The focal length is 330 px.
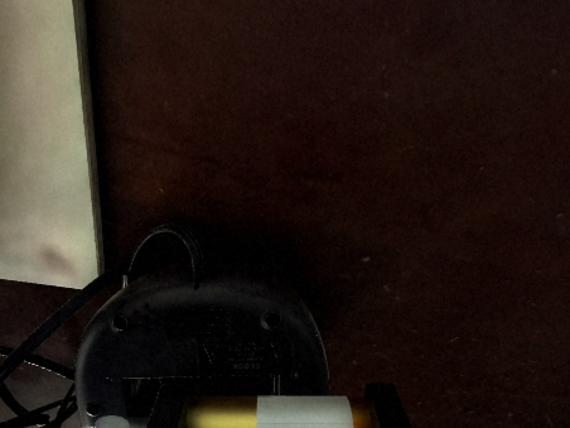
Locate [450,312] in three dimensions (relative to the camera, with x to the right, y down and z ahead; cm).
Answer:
(8.3, 5.0, 16.6)

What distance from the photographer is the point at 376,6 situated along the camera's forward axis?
0.115 metres

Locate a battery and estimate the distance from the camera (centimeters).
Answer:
(337, 417), 8.2 centimeters

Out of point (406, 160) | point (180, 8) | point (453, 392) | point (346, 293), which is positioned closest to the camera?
point (180, 8)

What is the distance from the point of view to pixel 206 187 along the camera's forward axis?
13.7 centimetres

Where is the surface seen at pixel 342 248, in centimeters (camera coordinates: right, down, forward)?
(2.6, 1.6, 15.0)

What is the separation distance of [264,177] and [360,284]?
0.070 meters

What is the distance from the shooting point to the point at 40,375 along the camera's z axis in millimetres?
174

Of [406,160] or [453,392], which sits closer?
[406,160]

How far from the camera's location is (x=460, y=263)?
0.156 metres

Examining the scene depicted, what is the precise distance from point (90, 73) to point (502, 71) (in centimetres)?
15.1

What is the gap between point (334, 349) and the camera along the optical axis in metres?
0.173

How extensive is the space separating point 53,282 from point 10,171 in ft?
0.169

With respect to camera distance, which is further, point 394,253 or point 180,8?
point 394,253

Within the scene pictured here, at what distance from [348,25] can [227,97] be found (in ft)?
0.161

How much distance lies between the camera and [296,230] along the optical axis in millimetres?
146

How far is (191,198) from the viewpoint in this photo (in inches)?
5.46

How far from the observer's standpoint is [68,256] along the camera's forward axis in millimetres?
140
